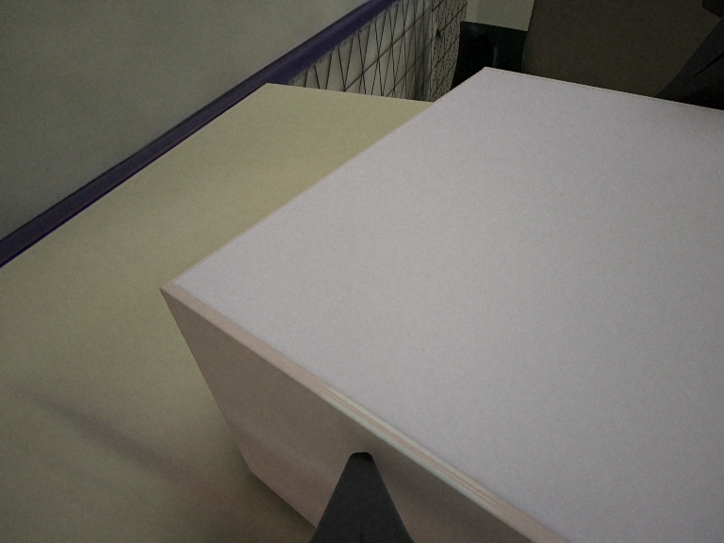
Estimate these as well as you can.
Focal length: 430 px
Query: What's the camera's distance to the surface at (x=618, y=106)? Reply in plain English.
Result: Roughly 8.2 in.
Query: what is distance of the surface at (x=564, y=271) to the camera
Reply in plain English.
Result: Looks like 5.0 in.
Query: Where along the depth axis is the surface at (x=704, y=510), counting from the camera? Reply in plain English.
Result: It's about 3.1 in away.
